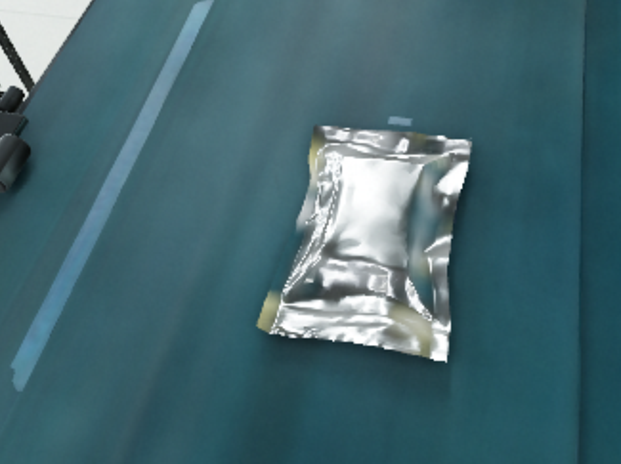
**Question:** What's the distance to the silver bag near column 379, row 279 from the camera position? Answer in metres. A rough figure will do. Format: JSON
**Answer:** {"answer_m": 0.40}

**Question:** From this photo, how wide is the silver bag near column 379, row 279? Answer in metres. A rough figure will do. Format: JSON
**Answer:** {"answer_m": 0.11}

